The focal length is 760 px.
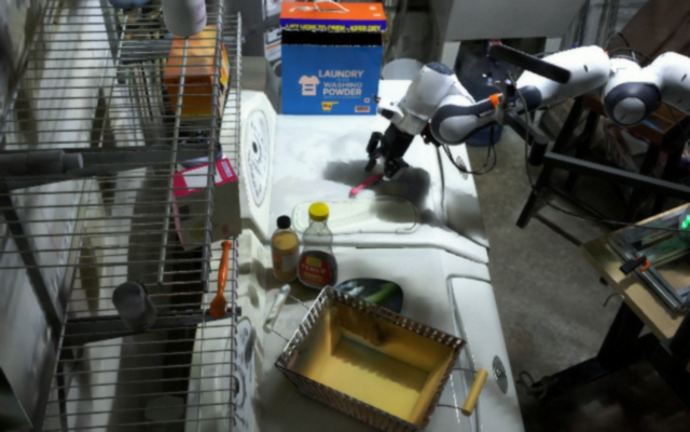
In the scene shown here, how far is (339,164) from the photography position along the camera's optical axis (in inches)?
81.82

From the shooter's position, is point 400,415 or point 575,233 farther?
point 575,233

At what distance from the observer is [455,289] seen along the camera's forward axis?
181.2 cm

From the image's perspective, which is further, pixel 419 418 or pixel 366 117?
pixel 366 117

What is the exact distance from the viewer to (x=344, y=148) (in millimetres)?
2126

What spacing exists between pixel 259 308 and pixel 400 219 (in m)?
0.444

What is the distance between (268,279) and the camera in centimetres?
179.6

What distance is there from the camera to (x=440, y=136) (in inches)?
70.74

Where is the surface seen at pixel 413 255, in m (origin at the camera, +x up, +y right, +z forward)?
(-0.096, 0.167, 1.864)

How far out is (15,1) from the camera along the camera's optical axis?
1.233m

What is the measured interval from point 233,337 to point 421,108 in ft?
2.692

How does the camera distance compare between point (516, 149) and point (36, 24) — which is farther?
point (516, 149)

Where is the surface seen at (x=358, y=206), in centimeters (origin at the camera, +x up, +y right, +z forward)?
(2.3, 3.4, 195.4)

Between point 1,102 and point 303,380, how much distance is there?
0.749m

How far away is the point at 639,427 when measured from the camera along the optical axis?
2.566 meters

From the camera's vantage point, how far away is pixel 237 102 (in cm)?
175.8

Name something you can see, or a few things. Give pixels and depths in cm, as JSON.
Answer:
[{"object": "wicker basket", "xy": [414, 364], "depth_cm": 163.5}, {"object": "blue box", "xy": [343, 46], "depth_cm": 205.0}]

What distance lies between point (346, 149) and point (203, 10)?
3.004 feet
